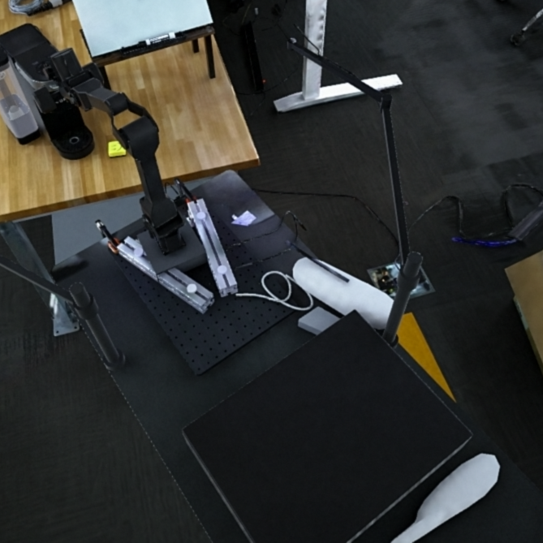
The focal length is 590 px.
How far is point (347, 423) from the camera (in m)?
1.230
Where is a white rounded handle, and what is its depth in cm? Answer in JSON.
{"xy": [458, 489], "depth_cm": 119.5}
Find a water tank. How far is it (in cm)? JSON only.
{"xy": [2, 75], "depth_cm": 170.3}
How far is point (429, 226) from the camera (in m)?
2.544
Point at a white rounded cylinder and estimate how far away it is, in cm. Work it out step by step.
Pixel: (364, 300)
Opposite edges: (325, 302), (342, 271)
Span in pixels = sqrt((342 - 325)^2 + (302 - 271)^2) = 35 px
Real span ≈ 8.8 cm
Distance = focal length * real span / span in pixels = 590 * 8.8 / 35 = 148.3 cm
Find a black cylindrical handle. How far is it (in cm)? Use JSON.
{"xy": [58, 2], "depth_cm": 234.1}
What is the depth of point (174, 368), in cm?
141.5
